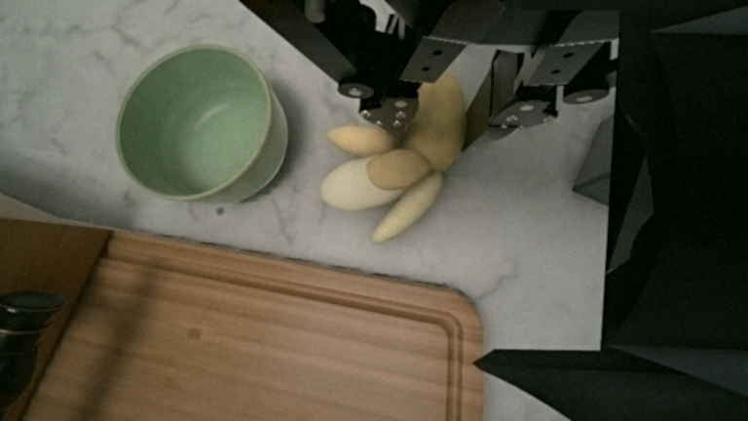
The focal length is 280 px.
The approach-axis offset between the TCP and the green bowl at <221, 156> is 3.1 centimetres.
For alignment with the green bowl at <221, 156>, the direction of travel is left.
